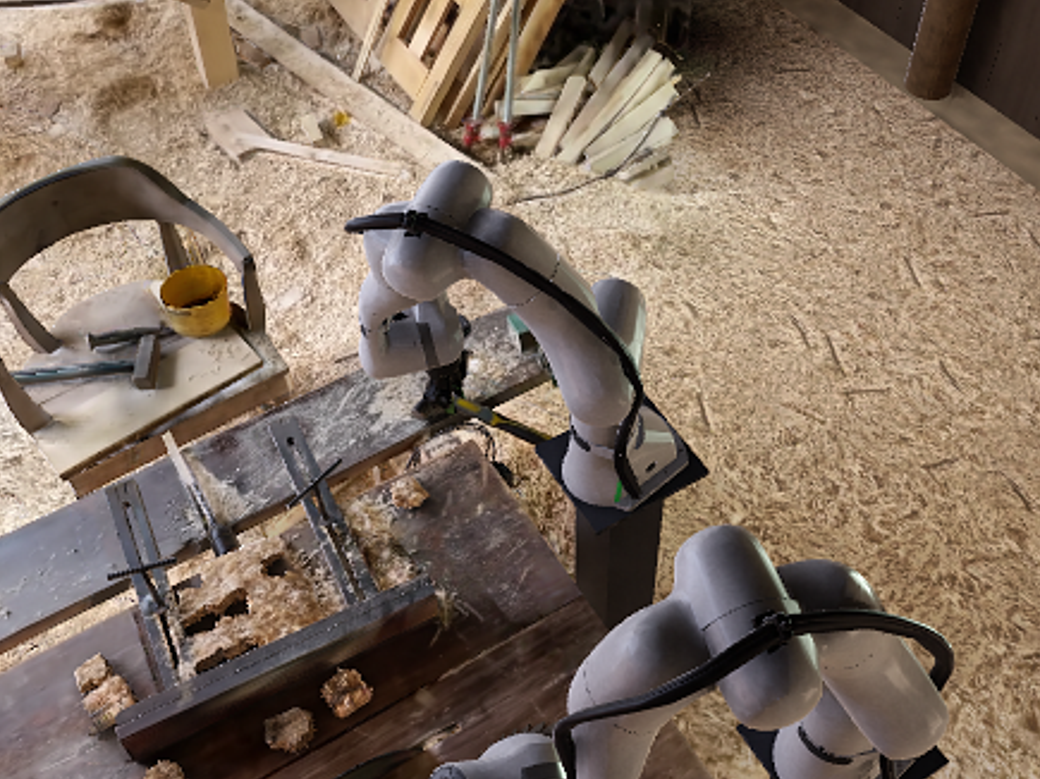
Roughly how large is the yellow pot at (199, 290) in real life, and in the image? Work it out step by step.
True size ≈ 17.6 cm
Edge pixels: (190, 265), (200, 339)
Size in the image = √((200 - 190)² + (339 - 265)²) = 75 px
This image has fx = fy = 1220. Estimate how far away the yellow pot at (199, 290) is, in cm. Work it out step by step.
Depth = focal length × true size / size in the image = 1220 × 17.6 / 75 = 286.3 cm
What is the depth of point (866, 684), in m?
1.42
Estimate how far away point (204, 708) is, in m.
1.83
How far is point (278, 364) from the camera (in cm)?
274.7
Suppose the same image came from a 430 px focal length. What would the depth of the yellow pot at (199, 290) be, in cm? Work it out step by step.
Depth = focal length × true size / size in the image = 430 × 17.6 / 75 = 100.9 cm
